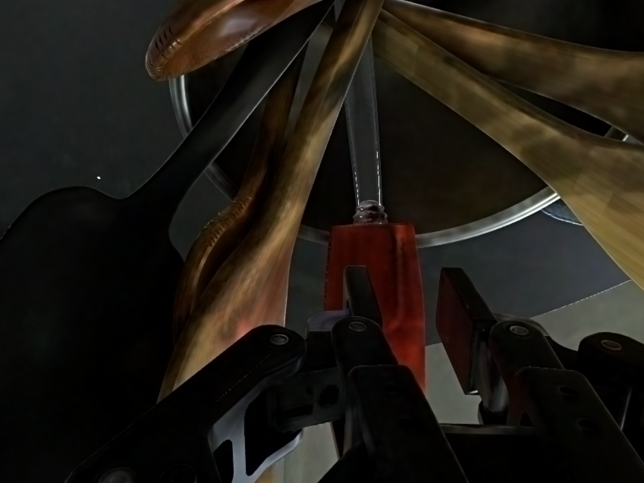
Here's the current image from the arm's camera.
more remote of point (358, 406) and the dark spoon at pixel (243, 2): the dark spoon at pixel (243, 2)
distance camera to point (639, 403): 12.4cm
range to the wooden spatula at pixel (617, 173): 15.9cm
